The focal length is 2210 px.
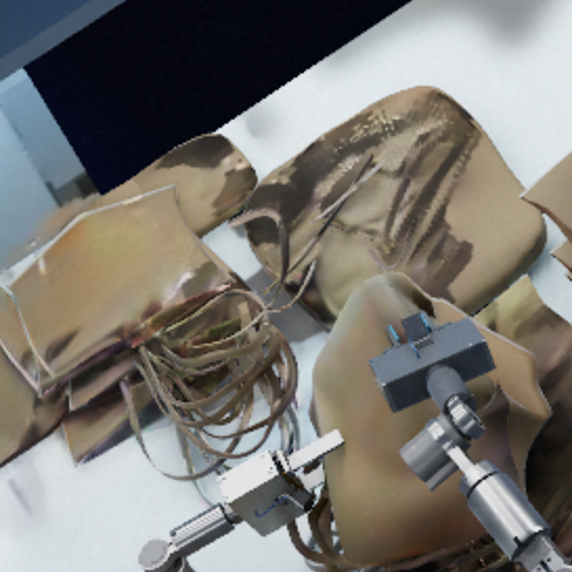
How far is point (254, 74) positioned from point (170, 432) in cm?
143.7

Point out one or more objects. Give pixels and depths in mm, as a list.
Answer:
- tote bag [126, 279]: 3648 mm

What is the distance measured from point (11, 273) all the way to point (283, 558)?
748 millimetres

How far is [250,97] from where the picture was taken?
4798 millimetres

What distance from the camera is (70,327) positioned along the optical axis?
3.64m

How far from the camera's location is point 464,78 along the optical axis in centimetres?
378.0

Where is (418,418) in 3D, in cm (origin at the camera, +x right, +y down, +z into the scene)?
(17.7, 17.6, 296.0)

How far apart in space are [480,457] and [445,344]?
8.08 inches

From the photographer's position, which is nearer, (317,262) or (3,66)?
(3,66)

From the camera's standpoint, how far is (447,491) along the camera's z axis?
2.98m

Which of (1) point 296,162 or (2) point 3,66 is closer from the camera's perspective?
(2) point 3,66

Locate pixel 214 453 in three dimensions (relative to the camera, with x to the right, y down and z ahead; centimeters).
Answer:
(-11.0, 26.0, 345.7)

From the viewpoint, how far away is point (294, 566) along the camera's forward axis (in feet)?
11.18

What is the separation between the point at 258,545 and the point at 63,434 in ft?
1.31

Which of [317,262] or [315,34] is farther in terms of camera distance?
[315,34]

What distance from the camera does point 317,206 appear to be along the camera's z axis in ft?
11.94

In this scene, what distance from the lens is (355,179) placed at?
143.62 inches

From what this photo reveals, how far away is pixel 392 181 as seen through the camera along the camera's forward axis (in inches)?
142.67
